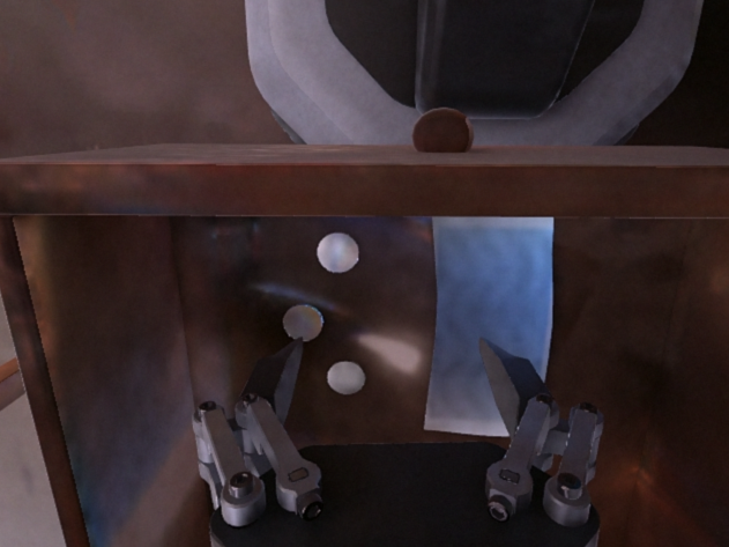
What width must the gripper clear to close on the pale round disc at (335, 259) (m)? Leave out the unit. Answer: 0.025
